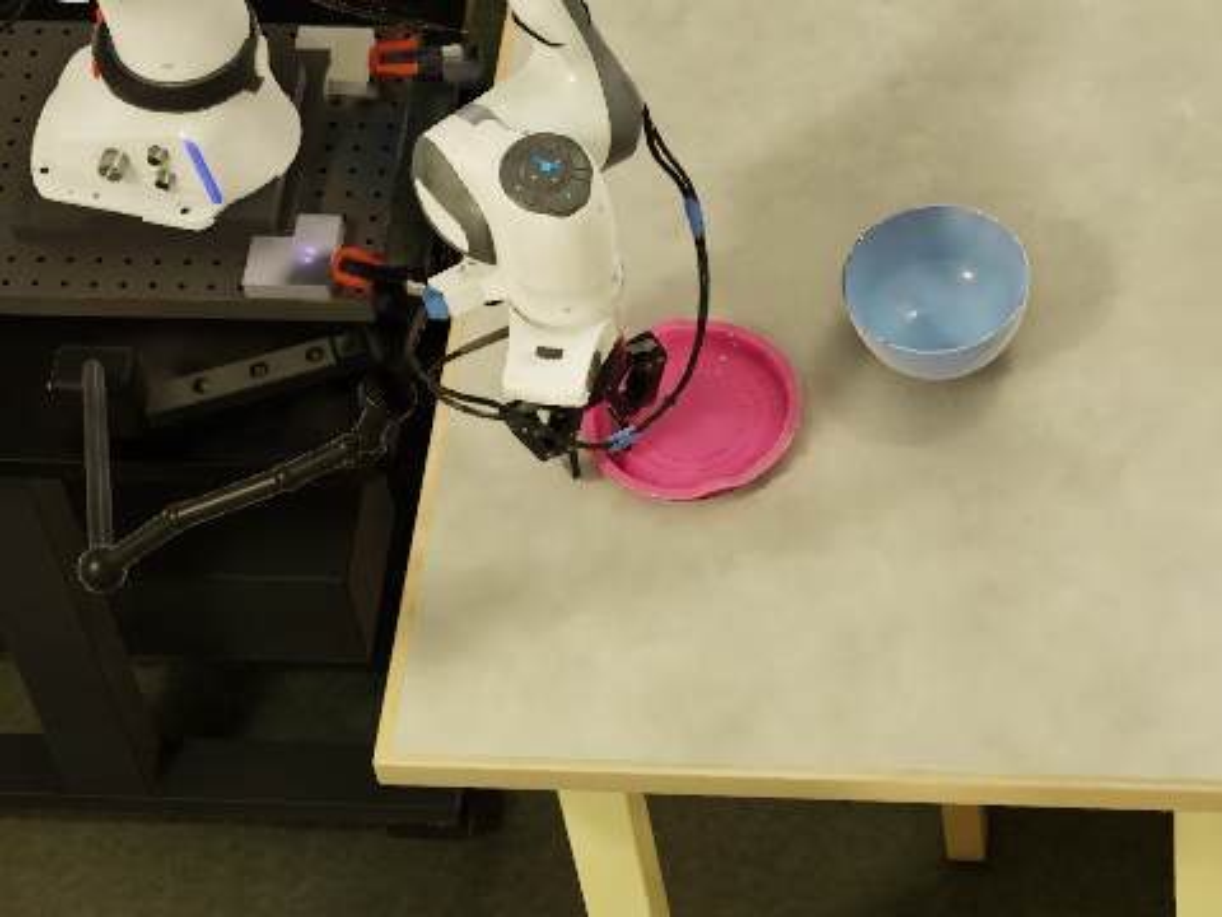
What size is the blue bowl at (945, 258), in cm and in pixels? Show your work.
Physical span ≈ 14.7 cm
Opposite edges: (843, 291), (1027, 291)
Apparent span = 1027 − 843 = 184 px
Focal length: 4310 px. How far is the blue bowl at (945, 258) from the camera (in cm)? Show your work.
Distance from the camera = focal length × physical span / apparent span = 4310 × 14.7 / 184 = 344.3 cm
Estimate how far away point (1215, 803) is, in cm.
321.6
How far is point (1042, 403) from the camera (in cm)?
342.3
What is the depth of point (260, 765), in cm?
407.3
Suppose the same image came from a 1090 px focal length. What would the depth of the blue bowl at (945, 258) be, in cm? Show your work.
Distance from the camera = focal length × physical span / apparent span = 1090 × 14.7 / 184 = 87.1 cm
